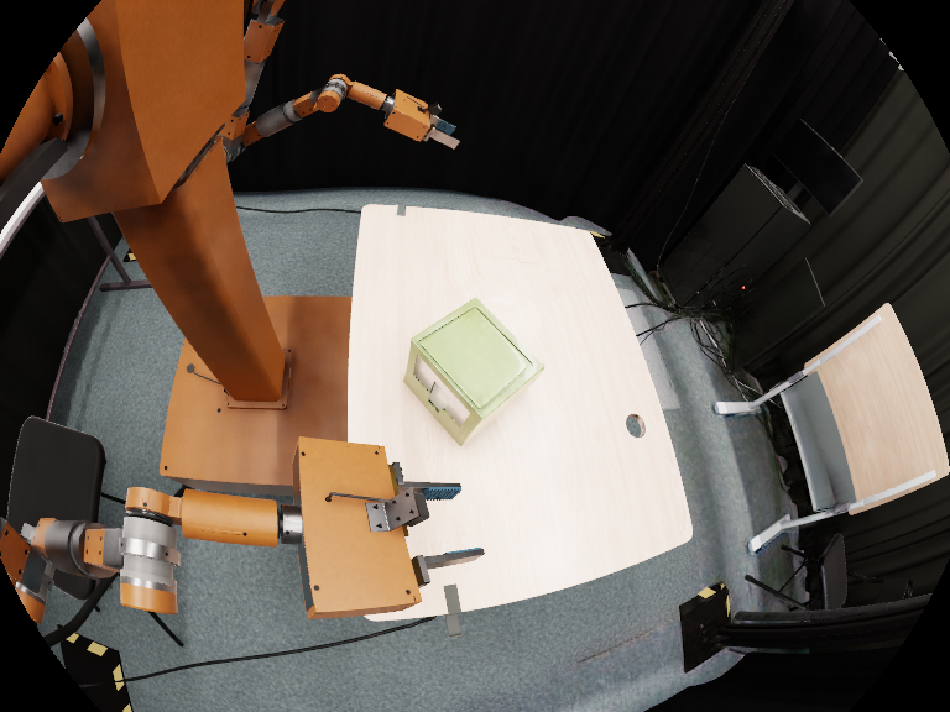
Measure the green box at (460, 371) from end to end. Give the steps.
Actual span ~ 17.0 cm
Edges: (423, 404), (509, 330)
Span in pixels = sqrt((509 - 423)**2 + (404 - 330)**2) = 113 px
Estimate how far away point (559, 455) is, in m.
0.558
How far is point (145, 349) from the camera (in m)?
0.971
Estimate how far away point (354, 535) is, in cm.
25.0
